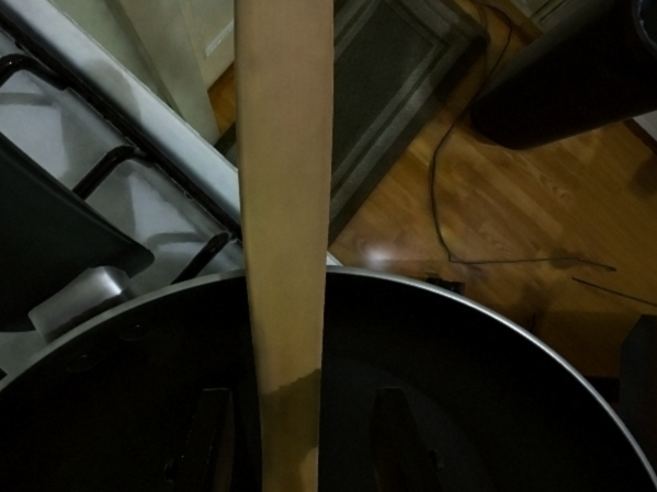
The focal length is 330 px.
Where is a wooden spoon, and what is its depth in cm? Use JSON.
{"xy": [283, 20], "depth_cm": 7.9}
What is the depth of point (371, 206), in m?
1.121
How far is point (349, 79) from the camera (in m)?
1.114
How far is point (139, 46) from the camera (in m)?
0.519
